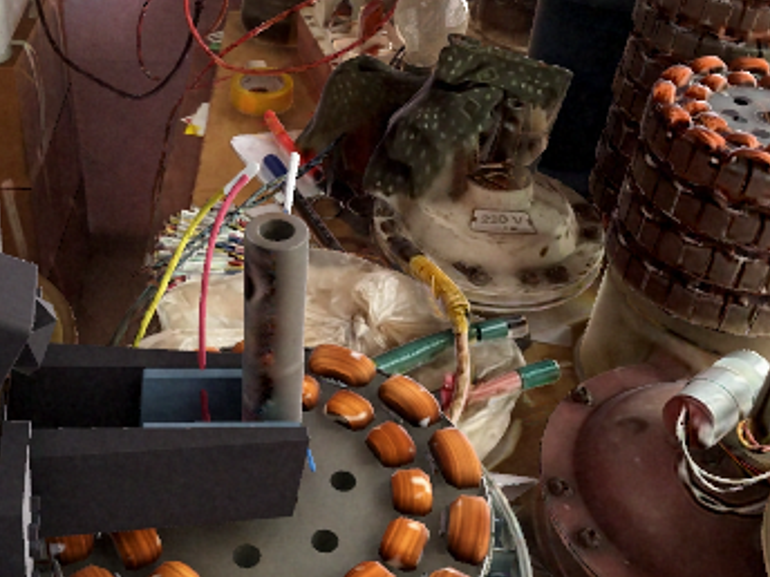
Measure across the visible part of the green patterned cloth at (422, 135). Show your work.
Real size: about 11.5 cm
Edges: (387, 202), (474, 38)
Apparent size = sqrt((474 - 387)^2 + (202 - 38)^2) = 186 px
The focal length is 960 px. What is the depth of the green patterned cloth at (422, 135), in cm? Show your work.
Distance = focal length * real size / apparent size = 960 * 11.5 / 186 = 59.4 cm
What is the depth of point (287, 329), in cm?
21.6
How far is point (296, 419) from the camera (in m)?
0.238
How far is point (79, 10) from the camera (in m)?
1.629
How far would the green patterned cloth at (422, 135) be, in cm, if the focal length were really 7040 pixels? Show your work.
Distance = focal length * real size / apparent size = 7040 * 11.5 / 186 = 435.3 cm
